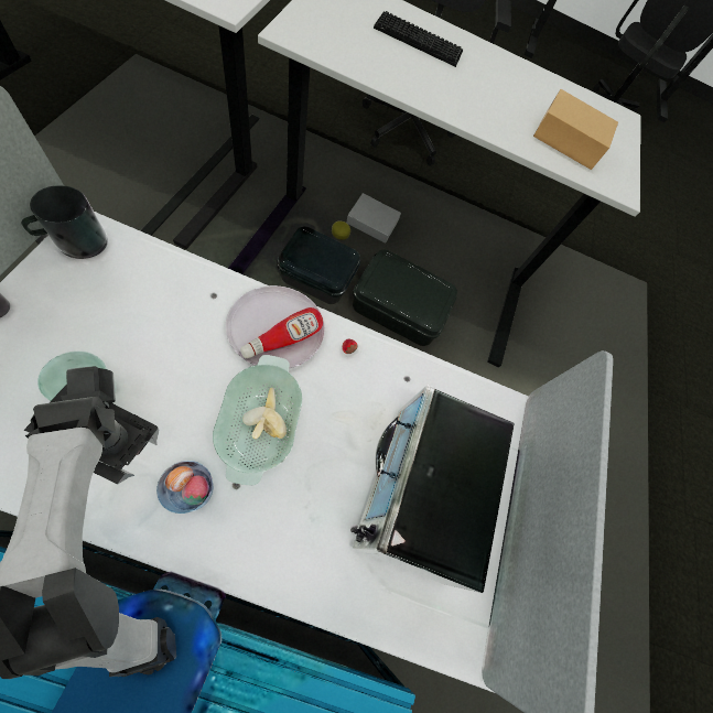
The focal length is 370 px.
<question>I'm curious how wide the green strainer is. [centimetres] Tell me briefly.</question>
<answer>Something like 18.4 cm.</answer>
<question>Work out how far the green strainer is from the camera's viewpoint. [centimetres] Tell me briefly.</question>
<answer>Estimated at 91.4 cm.</answer>
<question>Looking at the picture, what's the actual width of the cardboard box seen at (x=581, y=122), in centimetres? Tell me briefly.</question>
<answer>roughly 26.3 cm</answer>
